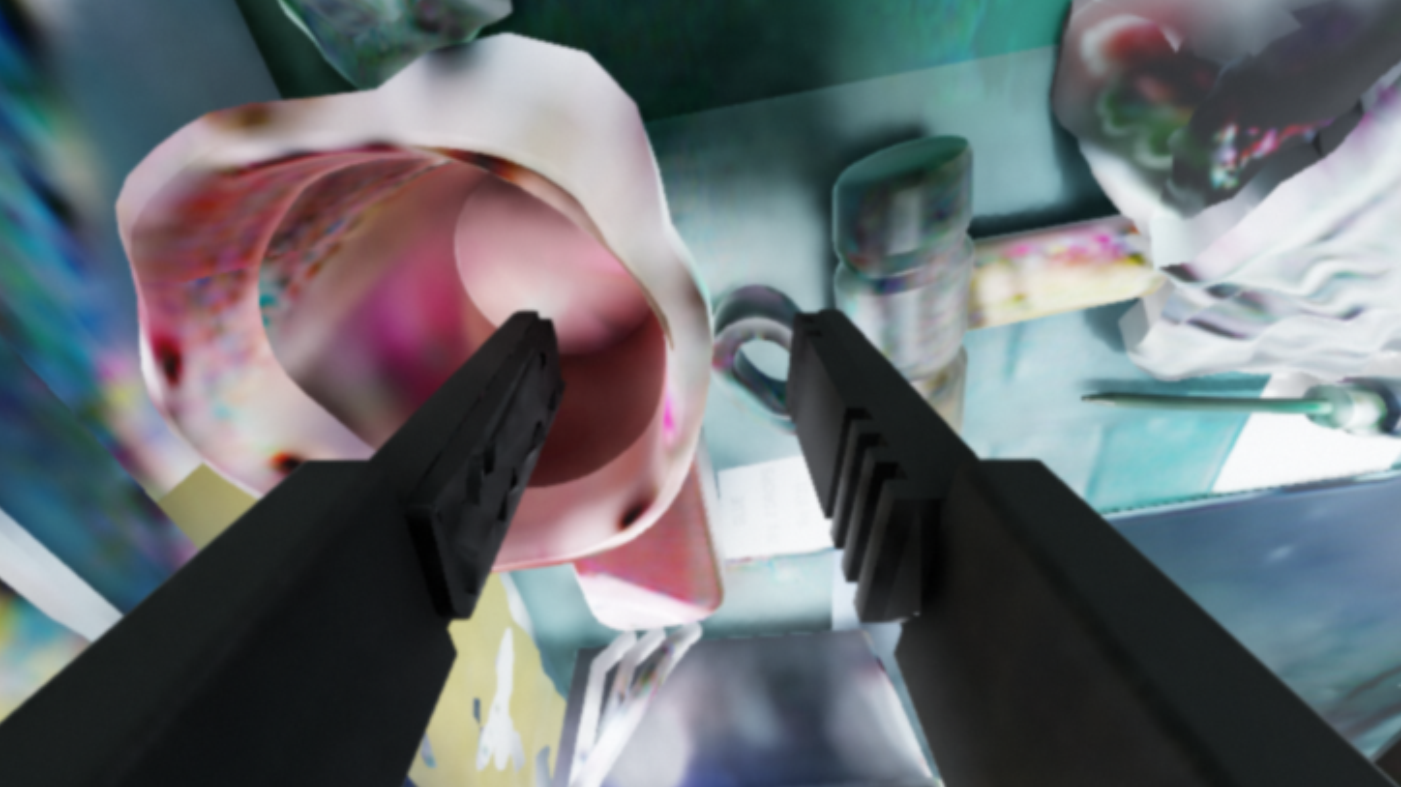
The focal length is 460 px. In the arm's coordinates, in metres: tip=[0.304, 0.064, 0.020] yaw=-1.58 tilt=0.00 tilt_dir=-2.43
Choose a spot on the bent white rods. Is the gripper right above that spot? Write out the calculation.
Bent white rods: at (618, 718)
Going straight down, the gripper lands at: (679, 298)
Gap right in the image ≈ -0.022 m
Gap up in the image ≈ -0.149 m
Image right, in the arm's axes = (cos(yaw), sin(yaw)) = (cos(-1.58), sin(-1.58)) = (-0.009, -1.000)
Image up, in the arm's axes = (-sin(yaw), cos(yaw)) = (1.000, -0.009)
Move = gap right * image right + gap up * image up = -0.022 * (-0.009, -1.000) + (-0.149) * (1.000, -0.009) = (-0.149, 0.023) m
New position = tip + move = (0.304, 0.064) + (-0.149, 0.023) = (0.155, 0.087) m
Distance to move = sqrt((-0.149)^2 + 0.023^2) = 0.151 m
Lined up (within 0.02 m)? 0.151 >= 0.02, so no
